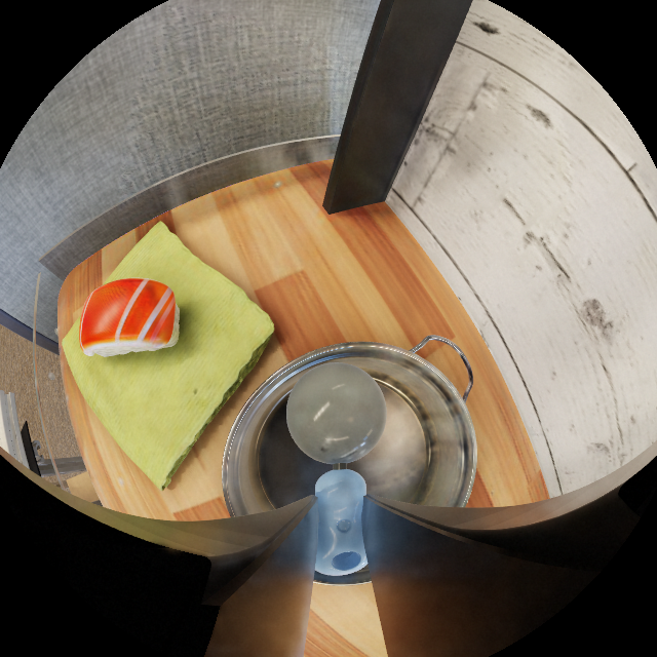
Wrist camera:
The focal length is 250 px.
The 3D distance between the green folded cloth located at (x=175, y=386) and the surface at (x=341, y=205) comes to 13.6 centimetres.
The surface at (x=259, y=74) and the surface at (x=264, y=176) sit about 8.0 centimetres from each other.
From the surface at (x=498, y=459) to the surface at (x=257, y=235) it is 19.3 centimetres.
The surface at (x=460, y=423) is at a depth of 9.0 centimetres.
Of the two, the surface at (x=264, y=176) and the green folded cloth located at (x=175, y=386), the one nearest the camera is the green folded cloth located at (x=175, y=386).
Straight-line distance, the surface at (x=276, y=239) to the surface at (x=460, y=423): 13.2 centimetres.
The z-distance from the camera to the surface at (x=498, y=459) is 11.0 centimetres.
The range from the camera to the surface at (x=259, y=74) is 10.3 centimetres.
